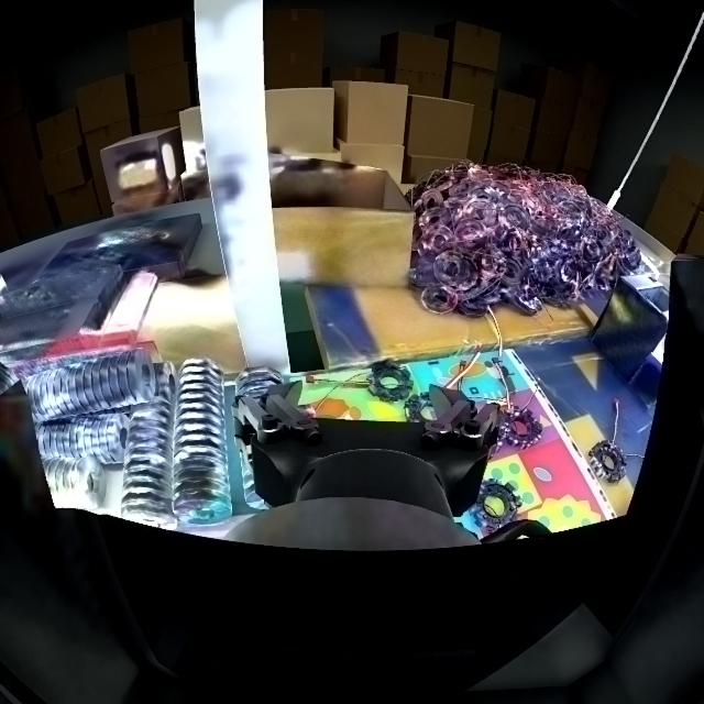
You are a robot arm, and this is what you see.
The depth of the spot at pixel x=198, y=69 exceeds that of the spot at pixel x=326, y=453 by 82 mm.
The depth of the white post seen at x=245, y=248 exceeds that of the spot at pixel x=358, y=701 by 319 mm.
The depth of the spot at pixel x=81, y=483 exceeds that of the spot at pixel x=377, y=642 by 258 mm.
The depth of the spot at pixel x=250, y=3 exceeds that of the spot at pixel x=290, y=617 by 154 mm.
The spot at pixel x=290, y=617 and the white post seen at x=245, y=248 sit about 358 mm from each other.
